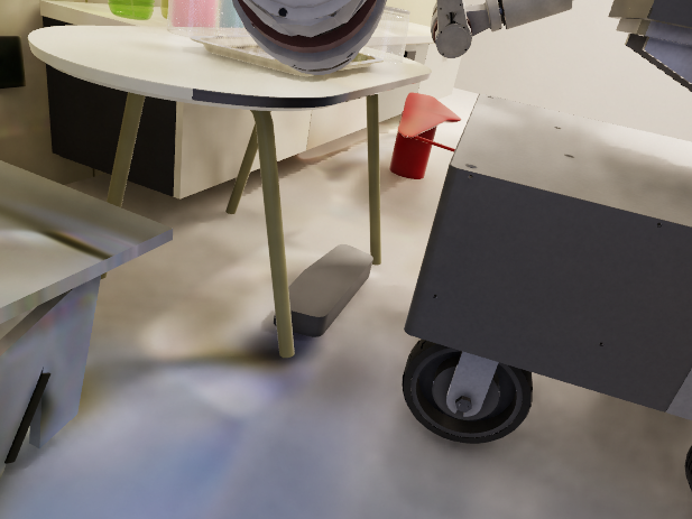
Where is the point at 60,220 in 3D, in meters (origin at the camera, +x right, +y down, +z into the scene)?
(-0.318, -0.043, 0.622)

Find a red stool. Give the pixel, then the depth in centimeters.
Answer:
[425,117], 170.0 centimeters

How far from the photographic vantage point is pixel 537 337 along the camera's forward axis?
1.883ft

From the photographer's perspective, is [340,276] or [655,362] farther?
[340,276]

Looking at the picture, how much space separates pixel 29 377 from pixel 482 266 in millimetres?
467

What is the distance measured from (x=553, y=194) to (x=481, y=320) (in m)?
0.149

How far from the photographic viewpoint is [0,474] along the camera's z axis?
0.557 meters

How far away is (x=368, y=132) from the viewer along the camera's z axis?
110.8 cm

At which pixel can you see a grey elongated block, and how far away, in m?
[341,265], 1.085 m

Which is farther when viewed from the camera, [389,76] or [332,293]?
[332,293]

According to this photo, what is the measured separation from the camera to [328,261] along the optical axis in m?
1.087

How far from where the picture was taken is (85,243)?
58.6 centimetres

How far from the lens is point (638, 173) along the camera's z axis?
658 mm

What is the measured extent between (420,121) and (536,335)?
115.5 centimetres

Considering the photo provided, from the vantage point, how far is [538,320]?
1.857 ft

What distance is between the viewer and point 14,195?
657mm

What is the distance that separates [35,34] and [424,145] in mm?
1264

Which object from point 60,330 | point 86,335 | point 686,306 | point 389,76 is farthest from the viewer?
point 389,76

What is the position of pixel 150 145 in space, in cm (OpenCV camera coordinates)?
(-38.4, -22.5, 110.9)

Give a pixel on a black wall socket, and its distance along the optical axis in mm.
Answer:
[1,68], 1058 mm
